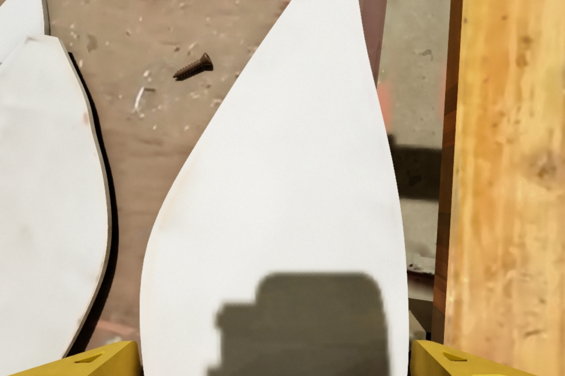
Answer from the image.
The separation between the fingertips and the screw measures 12 centimeters.
